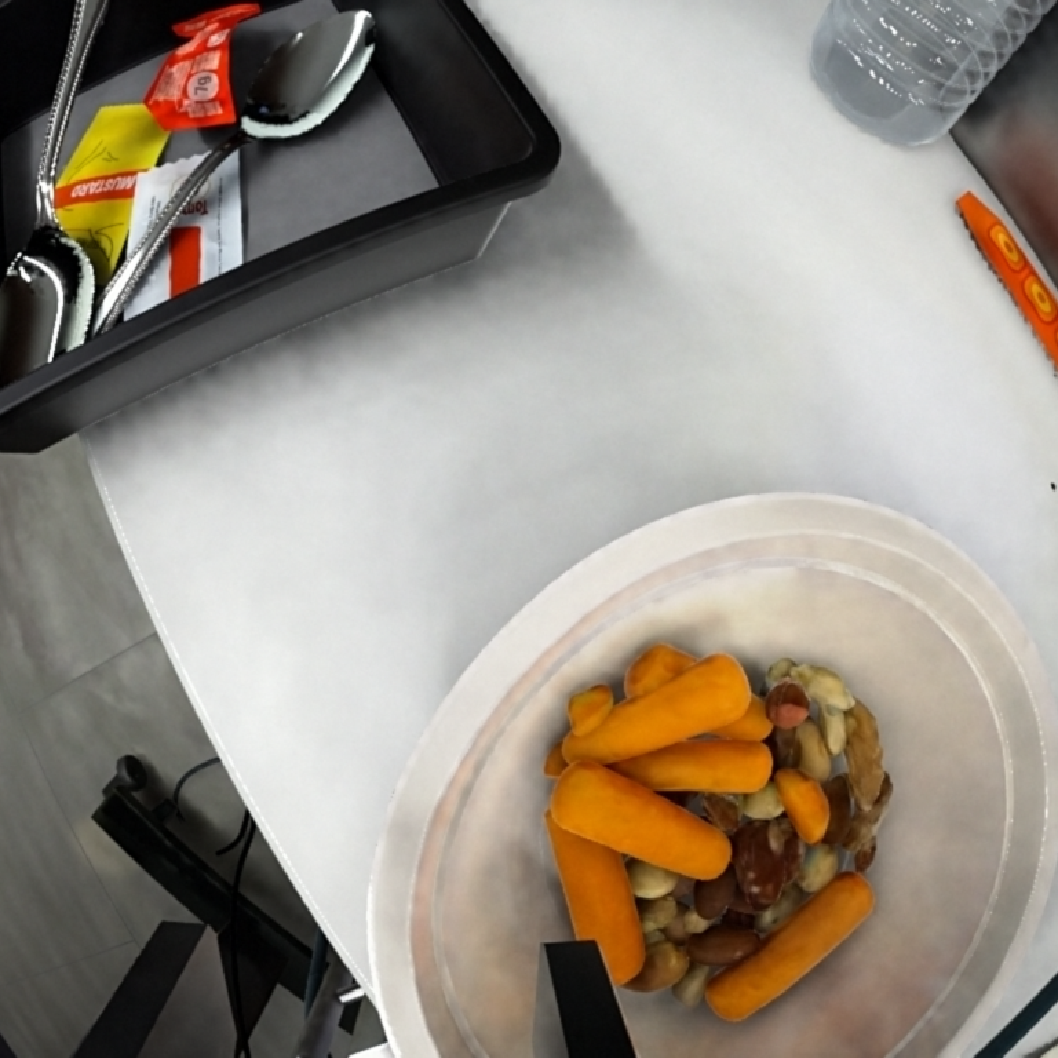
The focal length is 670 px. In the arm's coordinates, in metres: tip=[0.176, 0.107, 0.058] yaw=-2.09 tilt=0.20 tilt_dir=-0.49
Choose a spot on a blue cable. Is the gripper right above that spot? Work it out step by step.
Blue cable: at (1007, 1033)
Going straight down, the gripper lands at: (404, 893)
Error right in the image ~ 0.181 m
Error up in the image ~ -0.093 m
Image right, in the arm's axes = (cos(yaw), sin(yaw)) = (cos(-2.09), sin(-2.09)) = (-0.496, -0.868)
Image up, in the arm's axes = (-sin(yaw), cos(yaw)) = (0.868, -0.496)
Move = error right * image right + error up * image up = 0.181 * (-0.496, -0.868) + (-0.093) * (0.868, -0.496) = (-0.170, -0.111) m
Goal = tip + move = (0.176, 0.107) + (-0.170, -0.111) = (0.006, -0.004) m
Length of the move = sqrt((-0.170)**2 + (-0.111)**2) = 0.203 m
Lined up (within 0.02 m)? 0.203 >= 0.02, so no
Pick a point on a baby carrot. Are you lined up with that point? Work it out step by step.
Baby carrot: at (623, 806)
Going straight down, the gripper lands at: (404, 893)
Error right in the image ~ 0.043 m
Error up in the image ~ 0.007 m
Image right, in the arm's axes = (cos(yaw), sin(yaw)) = (cos(-2.09), sin(-2.09)) = (-0.496, -0.868)
Image up, in the arm's axes = (-sin(yaw), cos(yaw)) = (0.868, -0.496)
Move = error right * image right + error up * image up = 0.043 * (-0.496, -0.868) + 0.007 * (0.868, -0.496) = (-0.015, -0.041) m
Goal = tip + move = (0.176, 0.107) + (-0.015, -0.041) = (0.161, 0.066) m
Length of the move = sqrt((-0.015)**2 + (-0.041)**2) = 0.044 m
Lined up (within 0.02 m)? 0.044 >= 0.02, so no
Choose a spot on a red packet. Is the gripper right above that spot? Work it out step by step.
Red packet: at (172, 105)
Going straight down, the gripper lands at: (404, 893)
Error right in the image ~ -0.078 m
Error up in the image ~ 0.199 m
Image right, in the arm's axes = (cos(yaw), sin(yaw)) = (cos(-2.09), sin(-2.09)) = (-0.496, -0.868)
Image up, in the arm's axes = (-sin(yaw), cos(yaw)) = (0.868, -0.496)
Move = error right * image right + error up * image up = -0.078 * (-0.496, -0.868) + 0.199 * (0.868, -0.496) = (0.211, -0.031) m
Goal = tip + move = (0.176, 0.107) + (0.211, -0.031) = (0.387, 0.076) m
Length of the move = sqrt(0.211**2 + (-0.031)**2) = 0.213 m
Lined up (within 0.02 m)? 0.213 >= 0.02, so no
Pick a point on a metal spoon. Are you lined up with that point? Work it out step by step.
Metal spoon: at (24, 306)
Going straight down, the gripper lands at: (404, 893)
Error right in the image ~ -0.122 m
Error up in the image ~ 0.137 m
Image right, in the arm's axes = (cos(yaw), sin(yaw)) = (cos(-2.09), sin(-2.09)) = (-0.496, -0.868)
Image up, in the arm's axes = (-sin(yaw), cos(yaw)) = (0.868, -0.496)
Move = error right * image right + error up * image up = -0.122 * (-0.496, -0.868) + 0.137 * (0.868, -0.496) = (0.179, 0.038) m
Goal = tip + move = (0.176, 0.107) + (0.179, 0.038) = (0.355, 0.145) m
Length of the move = sqrt(0.179**2 + 0.038**2) = 0.183 m
Lined up (within 0.02 m)? 0.183 >= 0.02, so no
